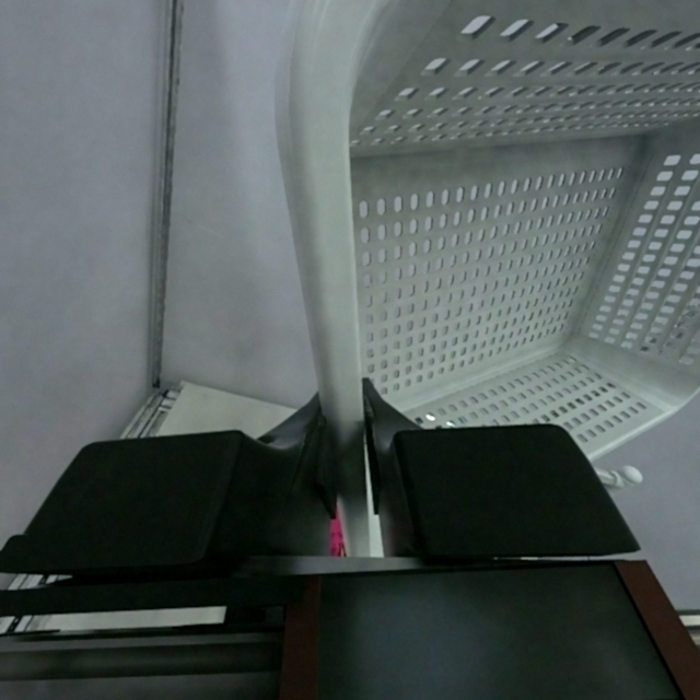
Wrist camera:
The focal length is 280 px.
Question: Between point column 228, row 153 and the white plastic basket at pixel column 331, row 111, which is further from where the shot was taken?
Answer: point column 228, row 153

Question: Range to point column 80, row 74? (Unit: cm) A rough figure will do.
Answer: 28

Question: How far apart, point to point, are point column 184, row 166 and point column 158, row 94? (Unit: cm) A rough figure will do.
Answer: 10

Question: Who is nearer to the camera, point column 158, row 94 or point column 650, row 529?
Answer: point column 158, row 94

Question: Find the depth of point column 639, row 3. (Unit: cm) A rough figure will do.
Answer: 7

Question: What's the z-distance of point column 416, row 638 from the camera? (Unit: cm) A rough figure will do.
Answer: 2

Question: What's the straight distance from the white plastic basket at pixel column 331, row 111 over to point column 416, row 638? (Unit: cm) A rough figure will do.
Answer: 7

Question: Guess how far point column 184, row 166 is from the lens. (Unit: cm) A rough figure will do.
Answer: 49

